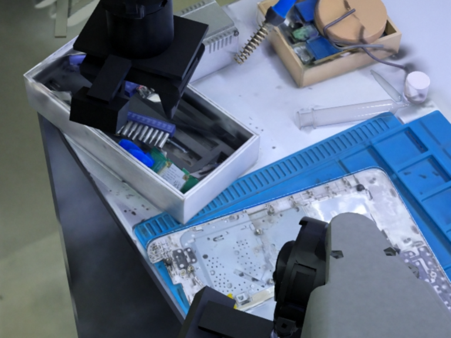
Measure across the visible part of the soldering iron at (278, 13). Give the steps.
True size ≈ 1.9 cm
Endpoints: (268, 7), (285, 17)
Size in pixels = √((285 - 268)² + (17 - 7)²) = 20 px
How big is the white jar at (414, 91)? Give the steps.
True size ≈ 3.3 cm
Endpoints: (412, 103), (420, 71)
Size in pixels = √((420 - 412)² + (103 - 71)²) = 33 px
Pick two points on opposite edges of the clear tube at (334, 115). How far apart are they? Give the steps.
True size ≈ 10.4 cm
Endpoints: (296, 120), (398, 108)
Size in pixels = √((398 - 296)² + (120 - 108)²) = 103 px
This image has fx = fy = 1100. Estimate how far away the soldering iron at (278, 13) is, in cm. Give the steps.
Distance from the camera = focal length × true size / size in pixels = 1100 × 1.9 / 20 = 104.5 cm
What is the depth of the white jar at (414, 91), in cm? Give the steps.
Distance from the camera = focal length × true size / size in pixels = 1100 × 3.3 / 33 = 110.0 cm
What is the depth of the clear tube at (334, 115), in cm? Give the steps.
Distance from the camera = focal length × true size / size in pixels = 1100 × 10.4 / 103 = 111.1 cm
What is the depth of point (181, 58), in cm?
95.1
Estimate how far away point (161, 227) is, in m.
1.03
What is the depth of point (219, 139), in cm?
106.9
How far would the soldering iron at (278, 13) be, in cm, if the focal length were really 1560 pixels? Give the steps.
Distance from the camera = focal length × true size / size in pixels = 1560 × 1.9 / 20 = 148.2 cm
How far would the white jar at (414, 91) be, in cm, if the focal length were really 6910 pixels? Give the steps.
Distance from the camera = focal length × true size / size in pixels = 6910 × 3.3 / 33 = 691.0 cm
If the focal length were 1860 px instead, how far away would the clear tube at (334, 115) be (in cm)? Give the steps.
Distance from the camera = focal length × true size / size in pixels = 1860 × 10.4 / 103 = 187.8 cm
